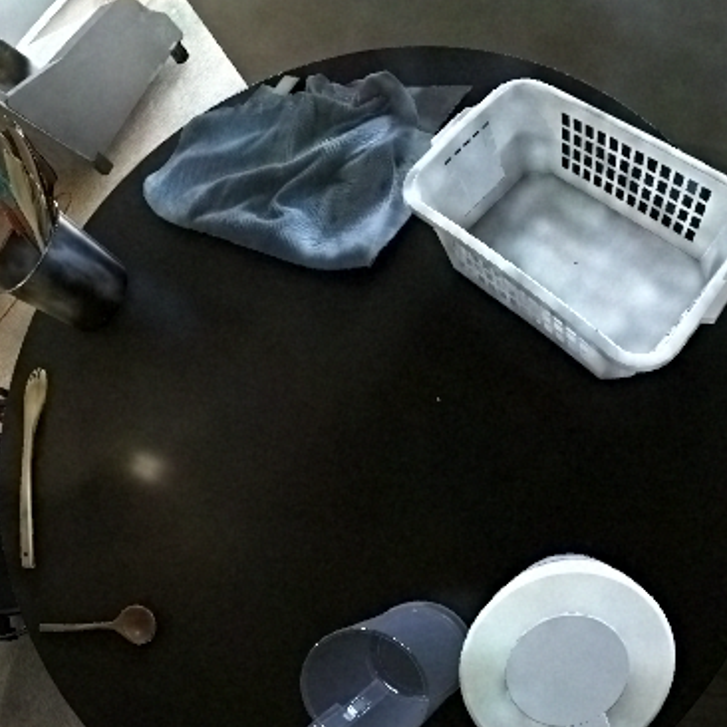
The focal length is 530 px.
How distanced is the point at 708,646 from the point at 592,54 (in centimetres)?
100.5

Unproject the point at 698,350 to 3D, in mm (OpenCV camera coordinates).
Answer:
(307, -6, 421)

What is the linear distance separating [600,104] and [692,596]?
54.7 cm

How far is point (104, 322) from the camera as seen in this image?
703mm

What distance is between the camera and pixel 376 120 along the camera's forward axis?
0.630m

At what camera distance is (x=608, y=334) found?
0.458 m

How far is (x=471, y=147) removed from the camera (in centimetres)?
47.9

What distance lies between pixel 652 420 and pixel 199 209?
0.620 meters

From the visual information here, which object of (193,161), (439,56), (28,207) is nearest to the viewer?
(28,207)

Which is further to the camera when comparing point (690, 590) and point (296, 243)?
point (296, 243)

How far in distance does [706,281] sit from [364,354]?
35.3cm

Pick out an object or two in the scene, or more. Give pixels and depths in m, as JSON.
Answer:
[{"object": "white plastic basket", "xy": [622, 273], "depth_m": 0.470}, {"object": "wooden salad fork", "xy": [36, 402], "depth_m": 0.704}, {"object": "white canister", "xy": [582, 646], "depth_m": 0.212}, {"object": "blue-gray cloth", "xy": [332, 171], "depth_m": 0.630}, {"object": "clear mug", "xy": [372, 682], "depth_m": 0.402}]

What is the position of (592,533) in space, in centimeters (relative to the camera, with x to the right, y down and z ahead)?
(19.3, 14.9, 40.9)

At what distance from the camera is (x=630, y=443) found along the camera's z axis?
1.382 ft

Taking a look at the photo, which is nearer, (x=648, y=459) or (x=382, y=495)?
(x=648, y=459)

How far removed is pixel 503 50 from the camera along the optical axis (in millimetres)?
932

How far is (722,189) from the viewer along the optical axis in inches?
14.04

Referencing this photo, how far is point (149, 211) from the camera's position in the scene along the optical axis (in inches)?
30.03
